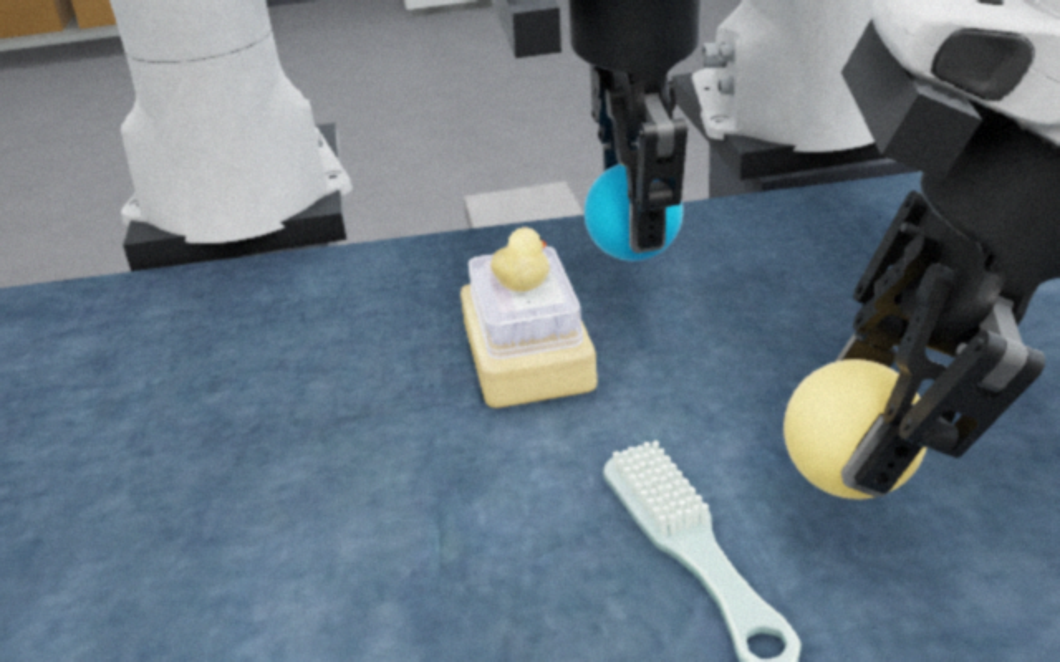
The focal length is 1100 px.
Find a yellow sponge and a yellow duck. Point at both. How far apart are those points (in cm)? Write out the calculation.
Yellow sponge: pixel (580, 378), depth ≈ 66.8 cm
Yellow duck: pixel (520, 255), depth ≈ 67.0 cm
Gap across the image ≈ 8.3 cm
Depth gap = 67.0 − 66.8 = 0.2 cm
Straight-line distance = √(gap across the image² + depth gap²) = √(8.3² + 0.2²) = 8.3 cm
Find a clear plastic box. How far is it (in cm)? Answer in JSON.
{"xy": [539, 330], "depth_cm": 65.9}
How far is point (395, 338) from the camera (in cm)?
74.9
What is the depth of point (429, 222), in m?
2.578
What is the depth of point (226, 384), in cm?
71.7
